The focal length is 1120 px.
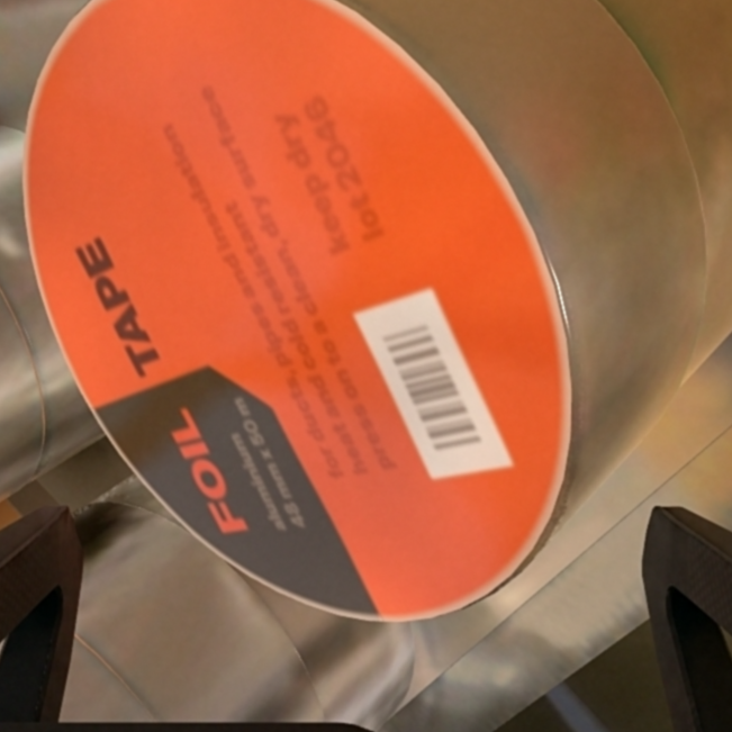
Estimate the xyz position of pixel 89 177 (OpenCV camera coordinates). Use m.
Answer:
(-0.053, -0.036, 0.214)

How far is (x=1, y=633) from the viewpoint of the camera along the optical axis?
0.459 feet

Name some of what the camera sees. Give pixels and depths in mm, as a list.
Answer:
- silver tape roll (332, 197): 180 mm

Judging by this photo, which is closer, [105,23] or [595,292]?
[595,292]

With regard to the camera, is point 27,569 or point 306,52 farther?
point 306,52

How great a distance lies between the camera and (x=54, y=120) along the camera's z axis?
213mm

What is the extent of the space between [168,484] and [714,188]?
0.13m

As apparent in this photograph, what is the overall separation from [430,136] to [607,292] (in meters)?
0.04

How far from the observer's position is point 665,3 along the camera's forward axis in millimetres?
210

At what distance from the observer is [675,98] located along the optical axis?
20.0cm

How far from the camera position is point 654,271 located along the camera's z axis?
0.18 m

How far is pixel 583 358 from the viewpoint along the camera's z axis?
6.60 inches

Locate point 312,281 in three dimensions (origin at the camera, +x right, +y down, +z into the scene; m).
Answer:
(-0.009, -0.014, 0.191)

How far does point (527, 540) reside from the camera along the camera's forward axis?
0.610 ft

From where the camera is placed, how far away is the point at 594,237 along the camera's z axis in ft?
0.56

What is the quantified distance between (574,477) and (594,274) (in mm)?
32

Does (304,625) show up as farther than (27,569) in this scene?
Yes

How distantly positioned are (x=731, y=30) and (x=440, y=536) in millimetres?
114
